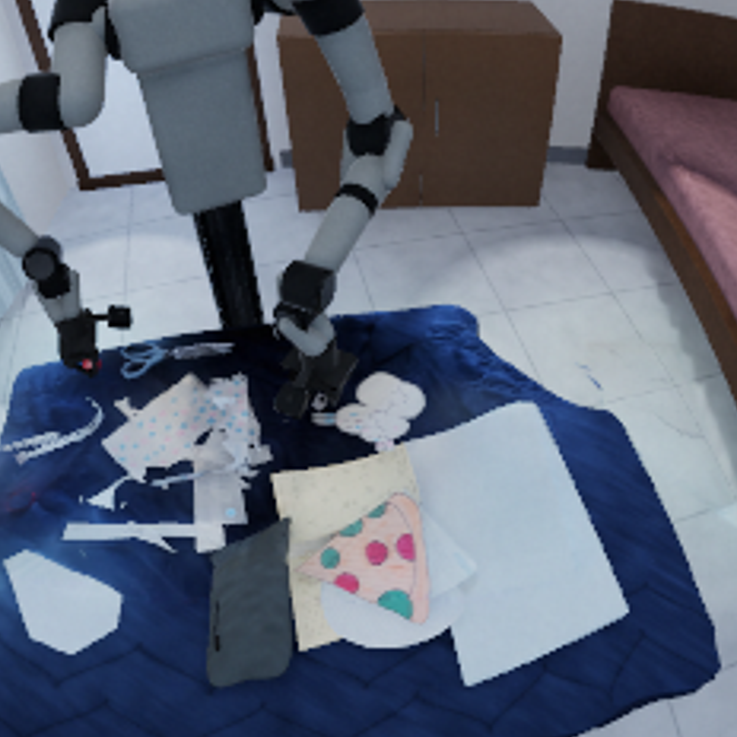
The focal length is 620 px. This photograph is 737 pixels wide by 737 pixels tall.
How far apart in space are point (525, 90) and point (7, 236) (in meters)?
1.866

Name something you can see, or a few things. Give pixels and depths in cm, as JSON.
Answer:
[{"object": "grey pencil case", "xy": [262, 627], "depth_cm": 75.5}, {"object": "large white rectangular sheet", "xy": [532, 554], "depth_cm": 83.8}, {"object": "navy blue quilted blanket", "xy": [36, 703], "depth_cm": 70.1}, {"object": "white paper offcut", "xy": [71, 617], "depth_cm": 78.9}]

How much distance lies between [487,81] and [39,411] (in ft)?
6.004

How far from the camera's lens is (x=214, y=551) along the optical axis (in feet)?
2.831

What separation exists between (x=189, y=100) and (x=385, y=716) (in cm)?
91.7

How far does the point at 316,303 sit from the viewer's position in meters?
0.818

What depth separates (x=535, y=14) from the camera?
206.2 centimetres

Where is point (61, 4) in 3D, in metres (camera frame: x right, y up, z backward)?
(-0.416, 0.526, -0.706)

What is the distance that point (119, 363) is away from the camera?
1.108 m

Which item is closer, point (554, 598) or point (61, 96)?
point (61, 96)

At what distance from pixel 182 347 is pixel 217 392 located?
131 millimetres

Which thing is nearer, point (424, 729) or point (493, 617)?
point (424, 729)

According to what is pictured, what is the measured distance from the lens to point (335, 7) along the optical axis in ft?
2.416

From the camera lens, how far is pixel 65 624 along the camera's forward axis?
78.1 centimetres

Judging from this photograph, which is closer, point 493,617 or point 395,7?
point 493,617

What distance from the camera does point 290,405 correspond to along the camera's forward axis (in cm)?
89.9

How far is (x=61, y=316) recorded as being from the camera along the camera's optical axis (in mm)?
965

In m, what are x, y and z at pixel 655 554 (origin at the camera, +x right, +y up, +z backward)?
(0.437, -0.271, -0.843)
